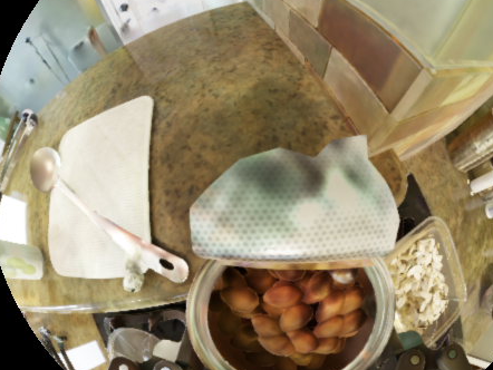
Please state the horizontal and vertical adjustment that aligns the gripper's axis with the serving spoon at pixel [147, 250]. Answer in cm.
left by 12.1, down by 2.0
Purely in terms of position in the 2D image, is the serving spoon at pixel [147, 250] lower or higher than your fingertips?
higher
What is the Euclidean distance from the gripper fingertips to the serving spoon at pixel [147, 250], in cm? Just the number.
13.0
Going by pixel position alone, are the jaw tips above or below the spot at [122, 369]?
above
